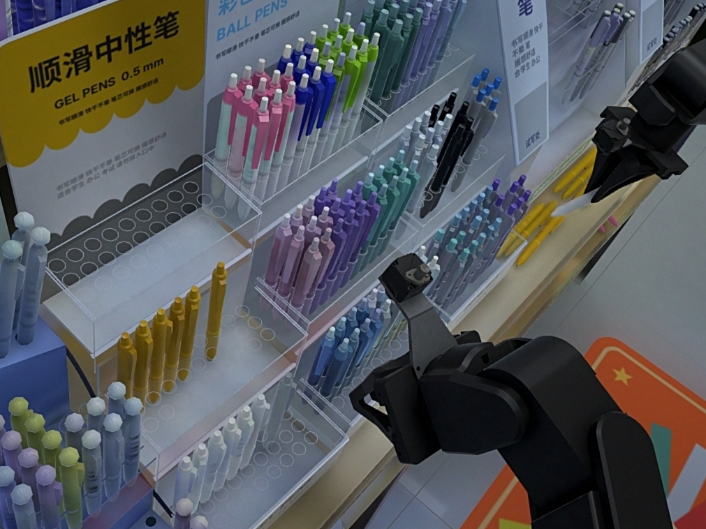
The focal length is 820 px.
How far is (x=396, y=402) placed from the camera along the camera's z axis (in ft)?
1.873

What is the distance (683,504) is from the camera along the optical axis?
1.797 meters

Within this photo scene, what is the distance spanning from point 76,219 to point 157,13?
166mm

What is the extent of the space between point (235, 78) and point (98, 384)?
0.869ft

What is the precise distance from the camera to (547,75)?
945 millimetres

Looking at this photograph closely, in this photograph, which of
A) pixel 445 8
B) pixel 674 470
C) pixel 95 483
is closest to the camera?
pixel 95 483

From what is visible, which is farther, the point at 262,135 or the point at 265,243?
the point at 265,243

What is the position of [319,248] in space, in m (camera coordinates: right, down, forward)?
(-0.029, -0.013, 0.706)

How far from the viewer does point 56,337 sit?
0.614m

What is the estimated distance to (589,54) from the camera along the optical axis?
108.0 centimetres

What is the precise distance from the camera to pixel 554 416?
0.495m

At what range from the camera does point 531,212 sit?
1.110m

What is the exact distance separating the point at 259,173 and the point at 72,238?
166mm

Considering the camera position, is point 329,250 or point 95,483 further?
point 329,250

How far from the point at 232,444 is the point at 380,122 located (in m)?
0.324

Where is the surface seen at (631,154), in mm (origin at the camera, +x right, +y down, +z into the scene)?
(313, -124, 926)

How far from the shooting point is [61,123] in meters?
0.556
